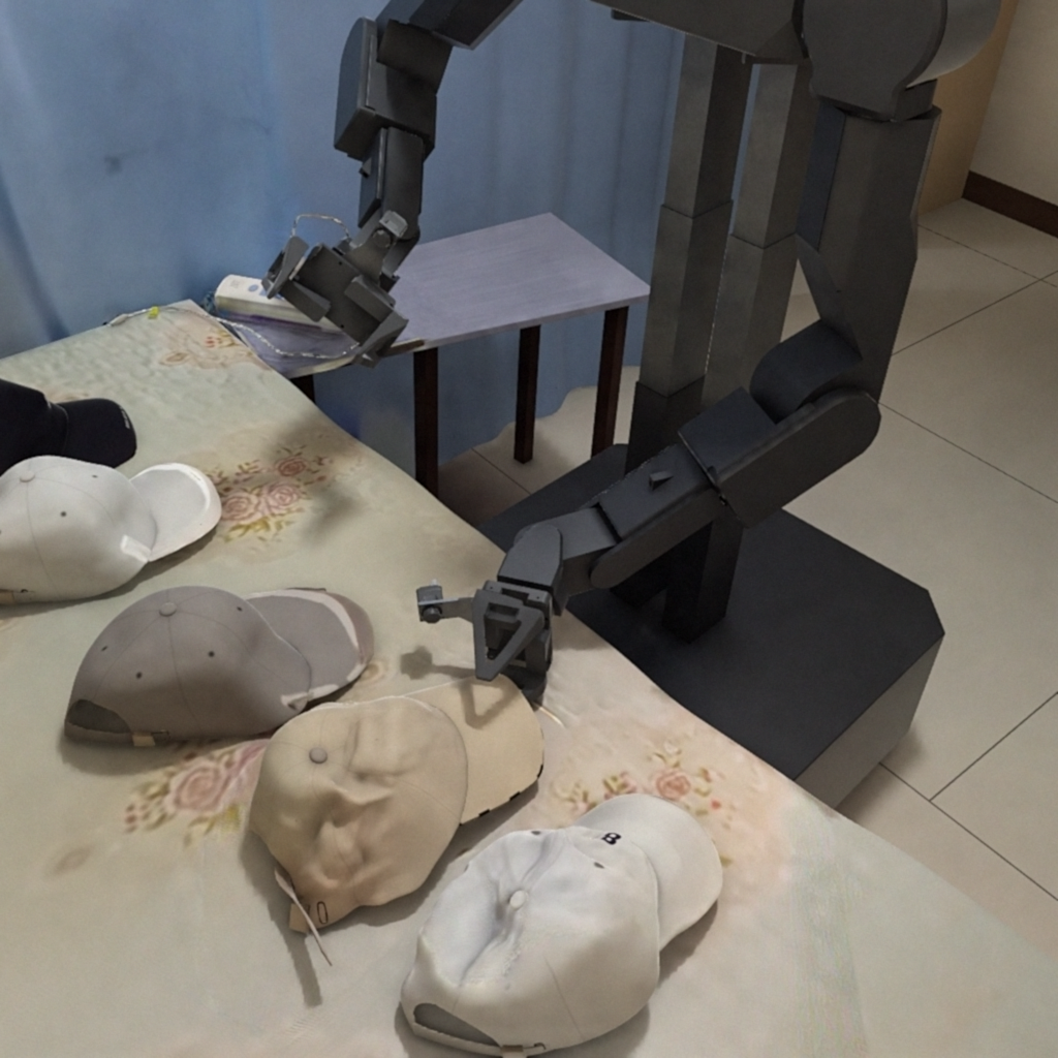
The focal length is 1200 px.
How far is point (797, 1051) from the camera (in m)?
0.908
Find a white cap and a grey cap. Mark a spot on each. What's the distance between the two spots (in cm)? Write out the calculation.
White cap: pixel (93, 553), depth ~ 121.1 cm
Grey cap: pixel (194, 656), depth ~ 104.7 cm
Offset in the image plane ~ 17.1 cm
Depth offset = 121.1 - 104.7 = 16.4 cm
Distance = sqrt(offset in the image plane**2 + depth offset**2) = sqrt(17.1**2 + 16.4**2) = 23.7 cm
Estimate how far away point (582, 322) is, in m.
2.457
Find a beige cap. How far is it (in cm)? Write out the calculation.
Pixel: (376, 808)
Edge pixels: (314, 708), (443, 851)
Apparent size = sqrt((443 - 314)**2 + (851 - 708)**2) = 193 px
Actual size ~ 16.1 cm
Depth = focal length * actual size / apparent size = 1200 * 16.1 / 193 = 100.1 cm
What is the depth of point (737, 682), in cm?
157.6
